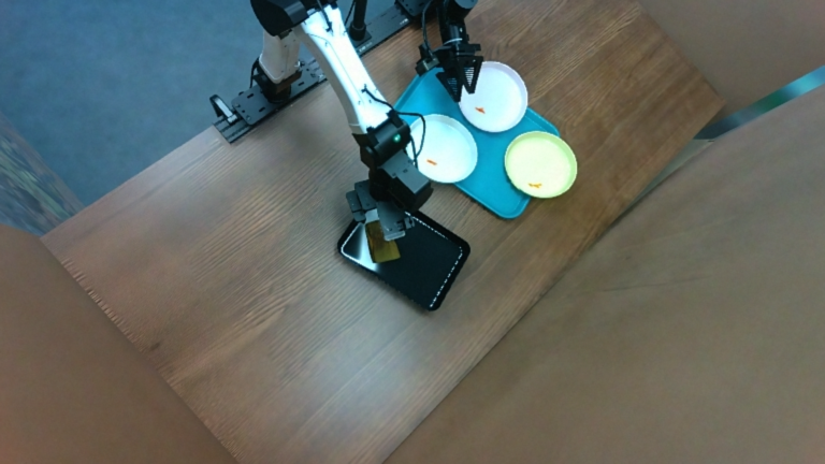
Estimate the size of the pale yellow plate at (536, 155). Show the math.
Actual size ≈ 18.3 cm
Opposite edges: (504, 164), (576, 164)
Apparent size = 576 − 504 = 72 px
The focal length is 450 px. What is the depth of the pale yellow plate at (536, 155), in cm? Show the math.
Distance from the camera = focal length × actual size / apparent size = 450 × 18.3 / 72 = 114.4 cm
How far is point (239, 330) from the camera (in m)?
0.946
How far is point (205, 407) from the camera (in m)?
0.903
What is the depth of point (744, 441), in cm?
38.9
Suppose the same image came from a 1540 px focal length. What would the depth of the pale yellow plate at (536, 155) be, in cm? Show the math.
Distance from the camera = focal length × actual size / apparent size = 1540 × 18.3 / 72 = 391.4 cm
